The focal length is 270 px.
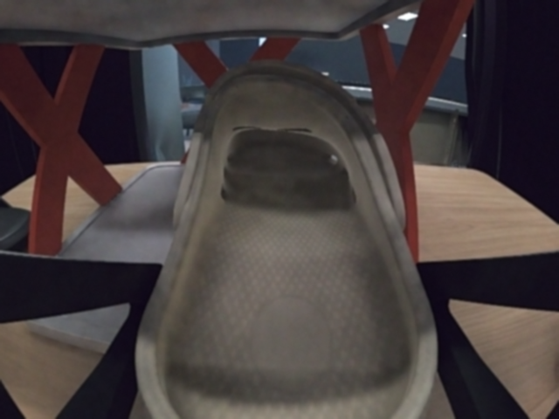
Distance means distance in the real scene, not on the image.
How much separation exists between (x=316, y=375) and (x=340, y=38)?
11.46 inches

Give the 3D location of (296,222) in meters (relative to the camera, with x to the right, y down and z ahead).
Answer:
(0.009, 0.007, 0.150)

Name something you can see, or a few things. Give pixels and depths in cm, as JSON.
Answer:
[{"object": "cream clog", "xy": [344, 321], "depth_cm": 8.1}]

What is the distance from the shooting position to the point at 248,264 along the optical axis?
0.354 ft

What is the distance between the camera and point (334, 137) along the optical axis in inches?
5.38

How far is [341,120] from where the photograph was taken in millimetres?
111

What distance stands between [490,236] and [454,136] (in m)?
1.53

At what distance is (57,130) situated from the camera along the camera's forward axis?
0.14m

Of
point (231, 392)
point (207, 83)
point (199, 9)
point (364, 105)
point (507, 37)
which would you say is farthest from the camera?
point (364, 105)

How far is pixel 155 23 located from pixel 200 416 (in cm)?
25.2

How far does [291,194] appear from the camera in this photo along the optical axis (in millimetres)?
185

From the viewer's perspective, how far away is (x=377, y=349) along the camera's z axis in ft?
0.22

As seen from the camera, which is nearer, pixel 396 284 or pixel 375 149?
pixel 396 284

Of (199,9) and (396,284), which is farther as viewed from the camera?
(199,9)

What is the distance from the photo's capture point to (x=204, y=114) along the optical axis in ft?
0.36

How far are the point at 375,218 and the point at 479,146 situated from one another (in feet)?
4.38

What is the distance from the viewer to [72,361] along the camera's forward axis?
0.310ft

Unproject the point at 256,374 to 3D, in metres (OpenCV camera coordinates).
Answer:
(-0.006, 0.045, 0.064)
